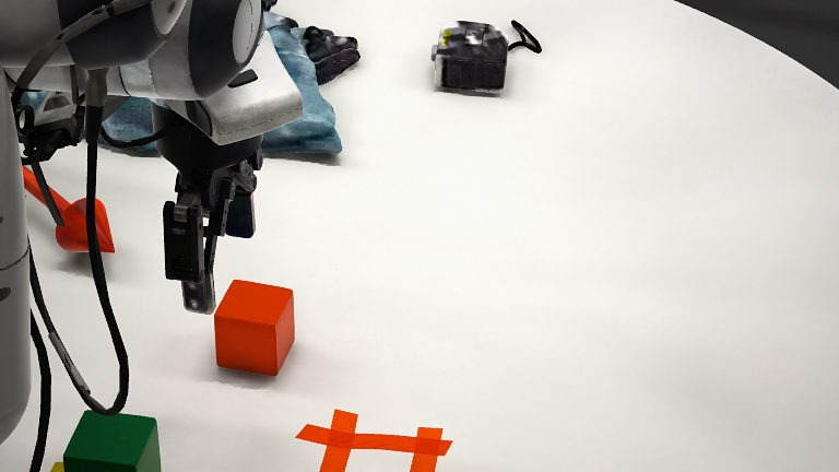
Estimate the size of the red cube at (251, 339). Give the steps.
Physical size ≈ 7.0 cm
Edges: (246, 372), (261, 283)
Size in pixels = √((261 - 246)² + (372 - 283)²) = 90 px
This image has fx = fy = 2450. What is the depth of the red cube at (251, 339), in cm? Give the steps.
Distance = focal length · physical size / size in pixels = 2450 · 7.0 / 90 = 190.6 cm
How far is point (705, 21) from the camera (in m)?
2.319
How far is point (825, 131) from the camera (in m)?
2.168
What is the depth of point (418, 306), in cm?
195.6
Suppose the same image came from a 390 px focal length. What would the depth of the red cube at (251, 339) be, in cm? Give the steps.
Distance = focal length · physical size / size in pixels = 390 · 7.0 / 90 = 30.3 cm
